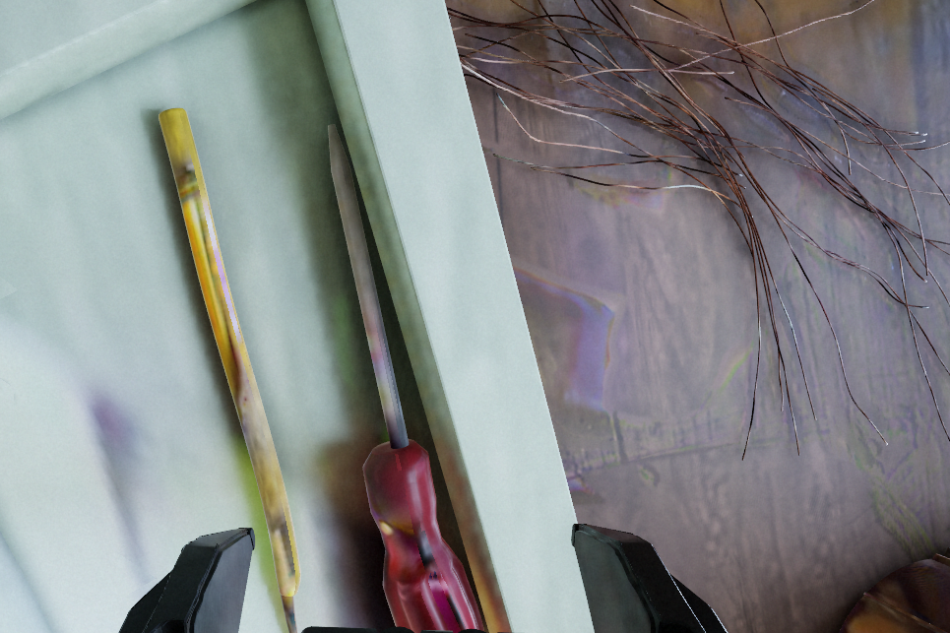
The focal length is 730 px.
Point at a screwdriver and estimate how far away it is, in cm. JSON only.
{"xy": [423, 571], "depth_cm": 21.5}
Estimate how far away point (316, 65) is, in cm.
21.1
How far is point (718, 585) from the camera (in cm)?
32.3
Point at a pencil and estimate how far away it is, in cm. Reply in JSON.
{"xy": [183, 134], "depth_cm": 19.8}
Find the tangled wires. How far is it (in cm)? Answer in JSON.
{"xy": [865, 125], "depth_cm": 29.9}
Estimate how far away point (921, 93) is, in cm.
31.2
